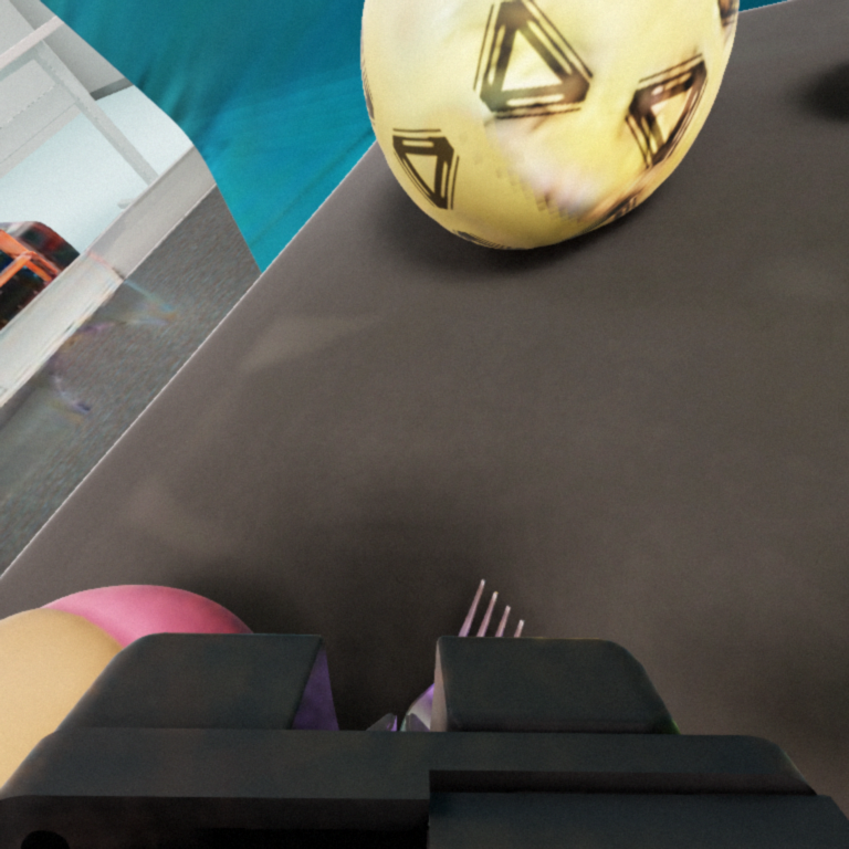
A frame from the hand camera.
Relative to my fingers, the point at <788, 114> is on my right.
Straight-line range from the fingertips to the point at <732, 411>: 15.3 cm.
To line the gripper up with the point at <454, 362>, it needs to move 2.3 cm to the right.
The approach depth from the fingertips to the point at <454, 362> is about 13.1 cm.
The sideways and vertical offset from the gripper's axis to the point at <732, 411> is 11.7 cm to the right and 8.1 cm up.
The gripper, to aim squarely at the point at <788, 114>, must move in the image up.
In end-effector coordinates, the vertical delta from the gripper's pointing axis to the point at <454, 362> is 8.5 cm up.
